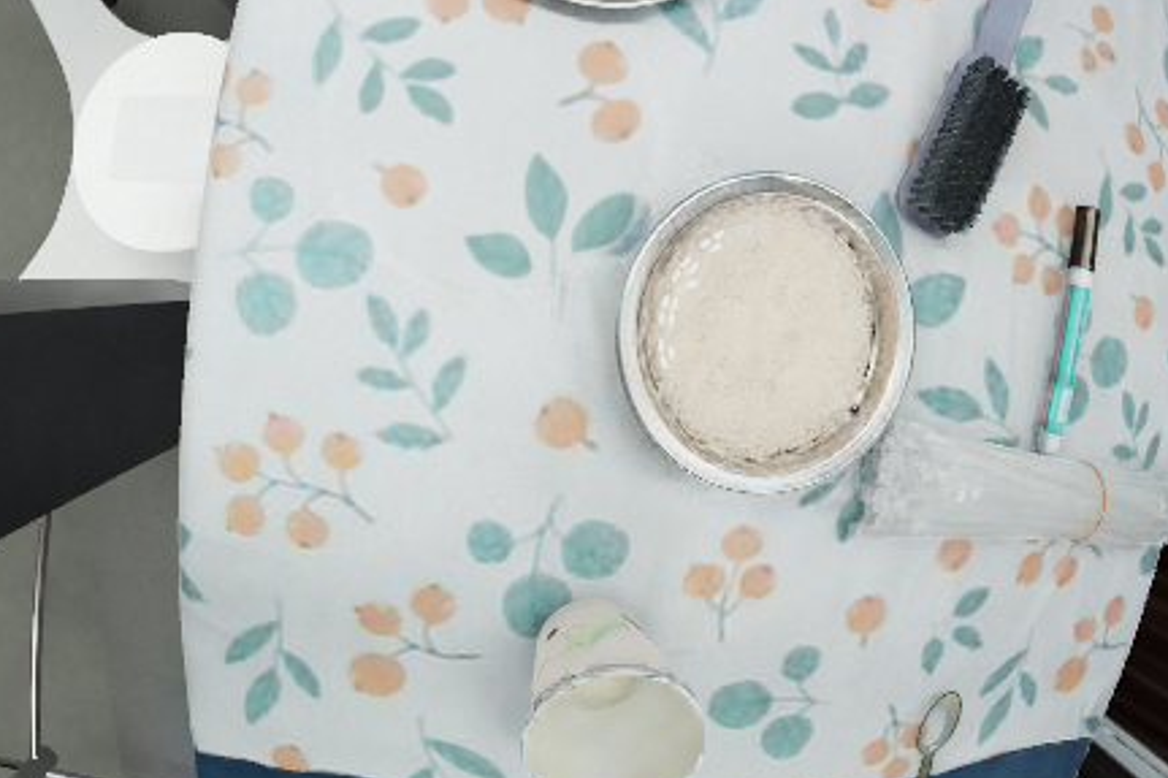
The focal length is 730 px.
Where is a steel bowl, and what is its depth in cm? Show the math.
Pixel: (811, 470)
Endpoints: (765, 170), (765, 495)
Span in the image = 495 - 170 = 325 px
Physical span ≈ 13.4 cm
Distance from the camera = focal length * physical span / span in the image = 730 * 13.4 / 325 = 30.1 cm
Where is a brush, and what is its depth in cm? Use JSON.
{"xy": [939, 182], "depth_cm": 28.8}
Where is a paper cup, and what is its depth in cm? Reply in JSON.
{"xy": [638, 719], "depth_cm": 30.7}
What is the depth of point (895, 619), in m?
0.344
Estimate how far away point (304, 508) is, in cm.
32.5
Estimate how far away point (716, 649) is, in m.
0.342
